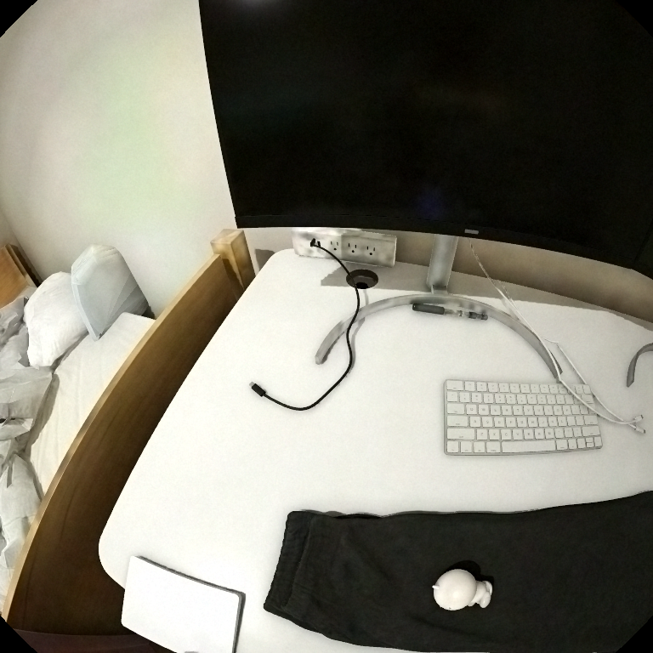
Along the viewing direction, how far away is the white rectangular slab at (150, 586)? [centimeters] Leave out the unit.
Answer:
22.7
Measure the straight-line distance from the pen at (436, 310) to the white keyboard at (500, 423). [centimeters] Leave out the unit.
Answer:
22.6
Camera distance of the small white round figurine at (453, 590)? [centimeters] Leave out the unit.
Answer:
18.8
